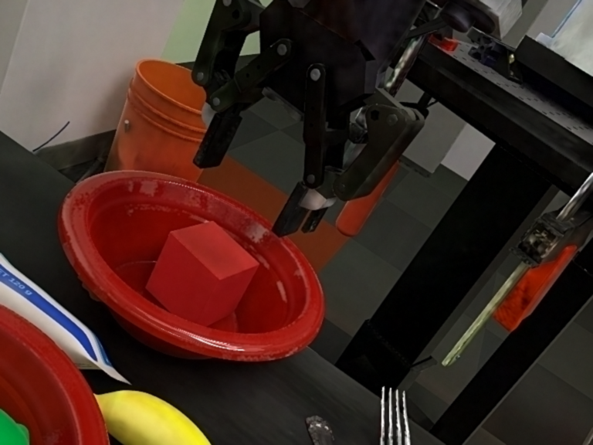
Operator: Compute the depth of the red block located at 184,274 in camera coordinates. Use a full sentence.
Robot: Along the camera's viewing axis, the red block located at 184,274 is 0.41 meters out.
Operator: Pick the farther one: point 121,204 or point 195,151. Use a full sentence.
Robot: Between point 121,204 and point 195,151, the object deeper in the scene is point 195,151.
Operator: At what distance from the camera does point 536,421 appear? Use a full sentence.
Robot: The distance from the camera to point 536,421 is 2.01 meters.
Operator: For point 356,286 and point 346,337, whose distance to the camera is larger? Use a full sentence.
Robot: Ranking point 356,286 and point 346,337 by depth, the farther comes out as point 356,286.
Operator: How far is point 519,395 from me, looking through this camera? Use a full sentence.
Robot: Point 519,395 sits 2.09 meters from the camera.
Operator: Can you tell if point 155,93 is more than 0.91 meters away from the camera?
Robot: yes
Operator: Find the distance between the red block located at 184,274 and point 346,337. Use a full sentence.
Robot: The straight-line distance between the red block located at 184,274 and point 346,337 is 1.52 meters.
